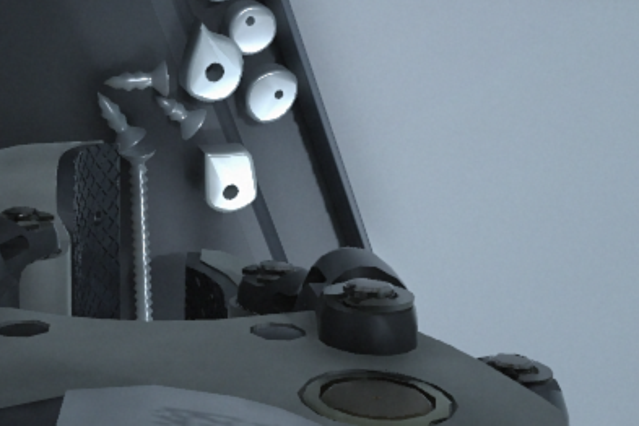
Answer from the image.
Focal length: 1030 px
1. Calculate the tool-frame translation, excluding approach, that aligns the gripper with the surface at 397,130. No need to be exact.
Right by 5 cm and up by 3 cm
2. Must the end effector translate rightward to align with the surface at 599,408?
Yep
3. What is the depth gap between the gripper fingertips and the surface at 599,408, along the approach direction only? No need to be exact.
7 cm
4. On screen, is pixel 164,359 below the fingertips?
Yep
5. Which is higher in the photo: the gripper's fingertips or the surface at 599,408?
The gripper's fingertips
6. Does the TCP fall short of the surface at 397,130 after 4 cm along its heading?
Nope
